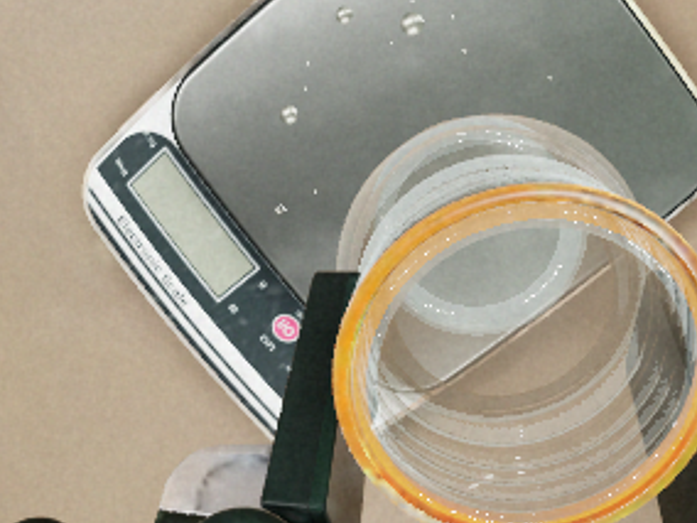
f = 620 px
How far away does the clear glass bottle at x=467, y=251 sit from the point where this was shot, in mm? The camera is 152 mm from the clear glass bottle at x=467, y=251.
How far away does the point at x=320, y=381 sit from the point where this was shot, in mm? The camera is 70 mm from the point at x=320, y=381.
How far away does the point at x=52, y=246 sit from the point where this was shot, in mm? The camera is 257 mm from the point at x=52, y=246.
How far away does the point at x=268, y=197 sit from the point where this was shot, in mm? The camera is 198 mm from the point at x=268, y=197.
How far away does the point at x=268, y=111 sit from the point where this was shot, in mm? The camera is 190 mm from the point at x=268, y=111.
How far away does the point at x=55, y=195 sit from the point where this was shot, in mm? The camera is 250 mm from the point at x=55, y=195.
